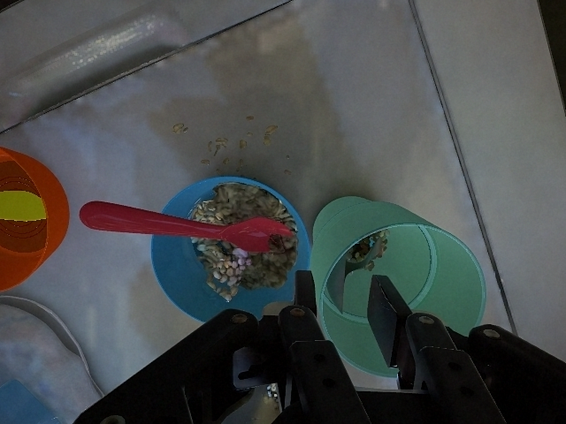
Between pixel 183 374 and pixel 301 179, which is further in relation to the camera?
pixel 301 179

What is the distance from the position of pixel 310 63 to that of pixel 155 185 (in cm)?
16.4

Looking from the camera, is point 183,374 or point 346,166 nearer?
point 183,374

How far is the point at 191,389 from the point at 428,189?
0.281 meters

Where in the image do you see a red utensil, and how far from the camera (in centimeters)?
[114,220], 25.6 centimeters

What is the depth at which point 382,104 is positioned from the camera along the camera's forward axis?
30.7 cm

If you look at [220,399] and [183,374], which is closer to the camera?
[183,374]

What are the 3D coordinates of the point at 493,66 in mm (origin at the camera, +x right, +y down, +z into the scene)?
(171, -118, 304)

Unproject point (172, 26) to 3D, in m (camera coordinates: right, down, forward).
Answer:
(-0.089, -0.149, 0.301)

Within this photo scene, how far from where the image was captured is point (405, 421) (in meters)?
0.083

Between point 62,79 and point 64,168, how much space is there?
0.250ft

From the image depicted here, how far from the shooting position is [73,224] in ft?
1.076

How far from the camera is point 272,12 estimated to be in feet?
0.972

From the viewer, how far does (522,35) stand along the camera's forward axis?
0.979ft

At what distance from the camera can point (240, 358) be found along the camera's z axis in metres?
0.113

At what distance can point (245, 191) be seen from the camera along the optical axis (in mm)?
306

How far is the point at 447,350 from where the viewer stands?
3.88 inches

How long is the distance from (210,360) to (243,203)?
0.709 feet
